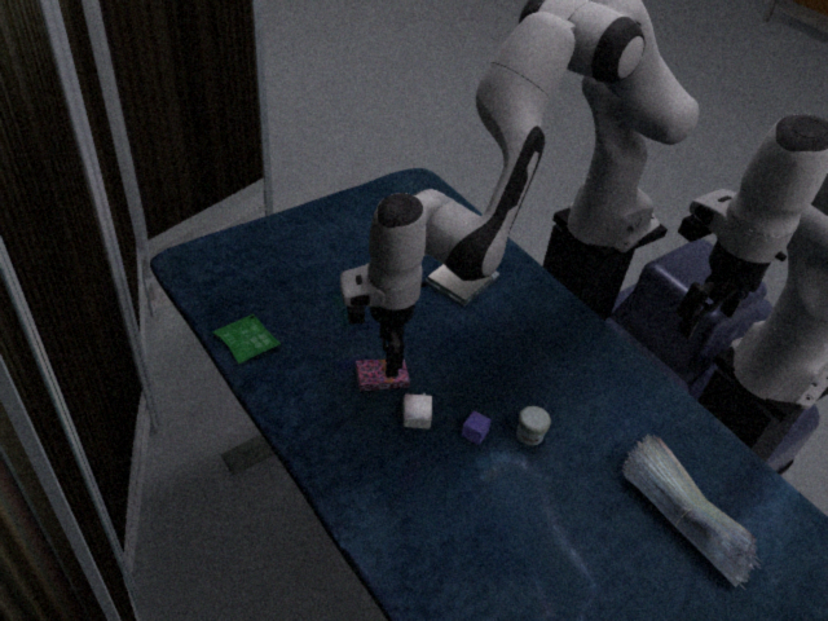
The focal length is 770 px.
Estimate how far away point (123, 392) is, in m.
1.838
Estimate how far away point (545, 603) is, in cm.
115.2
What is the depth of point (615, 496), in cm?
129.4
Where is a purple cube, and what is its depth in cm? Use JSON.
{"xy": [476, 424], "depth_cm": 133.1}
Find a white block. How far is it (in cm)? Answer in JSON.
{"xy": [418, 414], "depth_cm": 134.6}
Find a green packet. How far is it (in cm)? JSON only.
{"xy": [247, 342], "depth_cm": 145.7}
